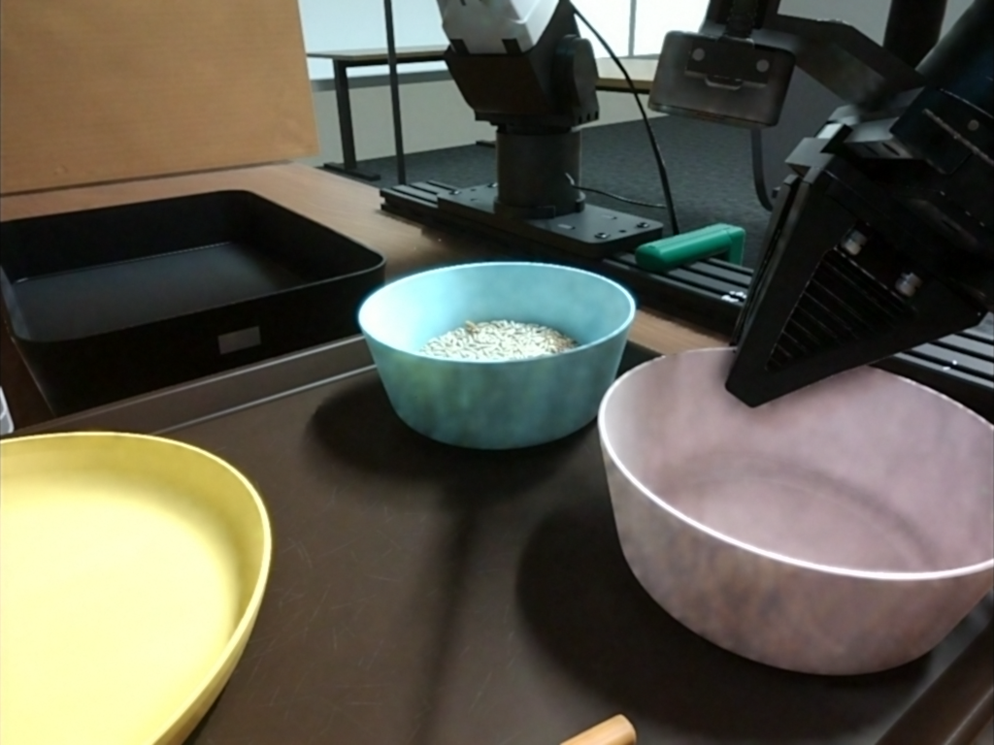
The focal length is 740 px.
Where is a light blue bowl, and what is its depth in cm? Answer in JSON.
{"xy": [536, 396], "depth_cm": 28.3}
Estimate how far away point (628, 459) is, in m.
0.251
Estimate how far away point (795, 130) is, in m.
1.820
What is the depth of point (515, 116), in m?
0.524
